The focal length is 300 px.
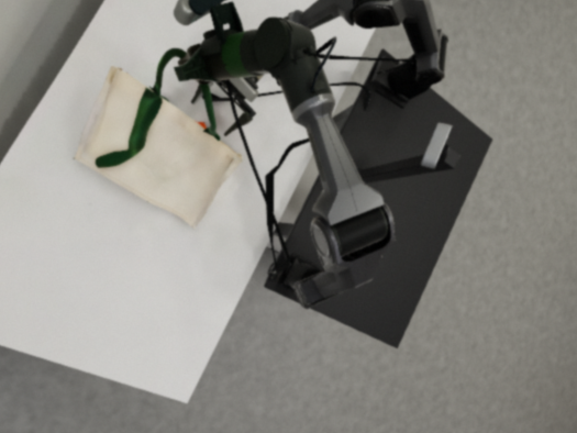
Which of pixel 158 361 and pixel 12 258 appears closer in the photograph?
pixel 12 258

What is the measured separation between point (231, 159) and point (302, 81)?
0.360m

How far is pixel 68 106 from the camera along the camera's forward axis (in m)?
0.708

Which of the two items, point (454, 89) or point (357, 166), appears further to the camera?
point (454, 89)

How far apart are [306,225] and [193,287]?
350 millimetres

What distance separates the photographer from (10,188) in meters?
0.670

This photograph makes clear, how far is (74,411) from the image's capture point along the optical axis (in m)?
1.336

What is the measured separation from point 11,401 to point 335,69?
190.9 centimetres

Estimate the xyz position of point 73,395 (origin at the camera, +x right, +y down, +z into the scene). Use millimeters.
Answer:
(-1019, 847, 1335)

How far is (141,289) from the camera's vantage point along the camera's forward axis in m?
0.761

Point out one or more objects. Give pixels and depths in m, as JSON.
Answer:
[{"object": "cream bag", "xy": [157, 136], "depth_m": 0.697}]

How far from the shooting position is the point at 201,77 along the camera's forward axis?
1.564 ft

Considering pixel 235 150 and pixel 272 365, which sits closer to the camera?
pixel 235 150

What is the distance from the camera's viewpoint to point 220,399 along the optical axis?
1.560 metres

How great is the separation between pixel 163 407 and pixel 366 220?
64.25 inches

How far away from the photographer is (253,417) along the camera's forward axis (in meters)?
1.621

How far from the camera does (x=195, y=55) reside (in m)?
0.456

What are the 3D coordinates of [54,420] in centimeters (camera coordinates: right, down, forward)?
(-109.6, 95.6, 131.0)
